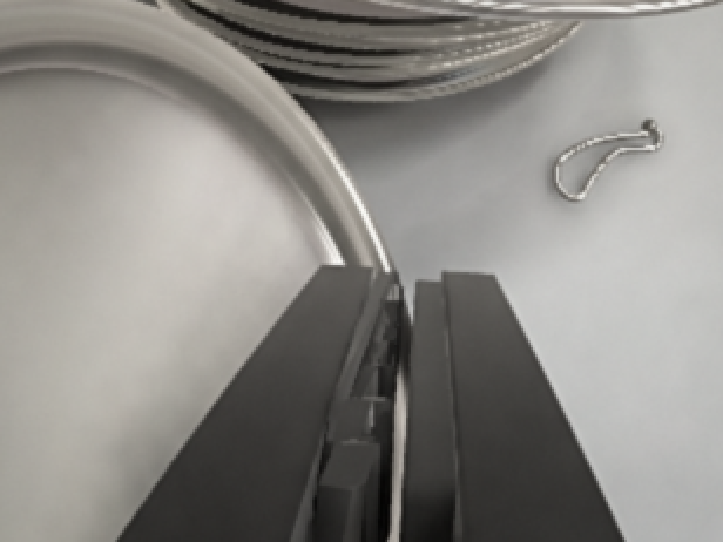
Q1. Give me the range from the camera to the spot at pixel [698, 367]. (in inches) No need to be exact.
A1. The depth is 7 in.

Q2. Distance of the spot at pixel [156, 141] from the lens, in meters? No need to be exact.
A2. Roughly 0.10 m from the viewpoint.

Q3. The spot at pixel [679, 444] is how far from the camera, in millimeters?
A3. It's 173 mm away.

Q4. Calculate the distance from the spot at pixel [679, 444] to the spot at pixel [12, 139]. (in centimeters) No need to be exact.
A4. About 18 cm, straight-line.

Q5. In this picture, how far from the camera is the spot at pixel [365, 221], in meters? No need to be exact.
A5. Approximately 0.08 m.

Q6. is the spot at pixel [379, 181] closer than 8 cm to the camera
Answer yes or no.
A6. No

